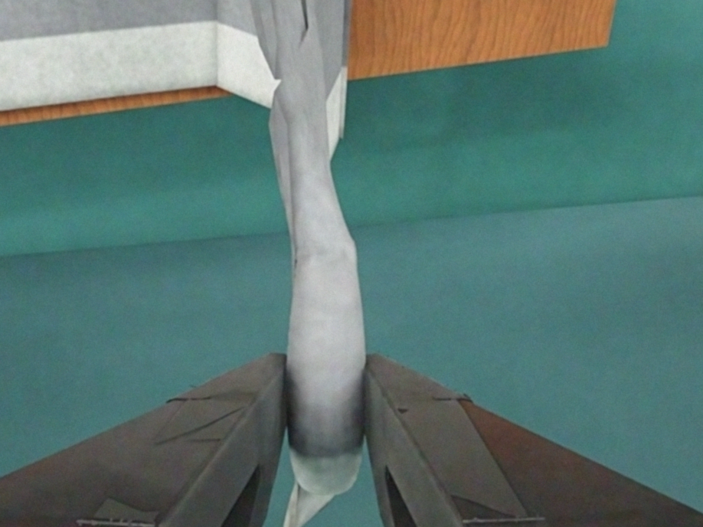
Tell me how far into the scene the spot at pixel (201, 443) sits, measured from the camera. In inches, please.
around 4.4 inches
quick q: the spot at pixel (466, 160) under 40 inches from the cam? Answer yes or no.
yes
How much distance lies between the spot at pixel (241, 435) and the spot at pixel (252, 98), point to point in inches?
around 10.7 inches
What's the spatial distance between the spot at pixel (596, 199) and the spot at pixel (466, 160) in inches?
around 4.6 inches
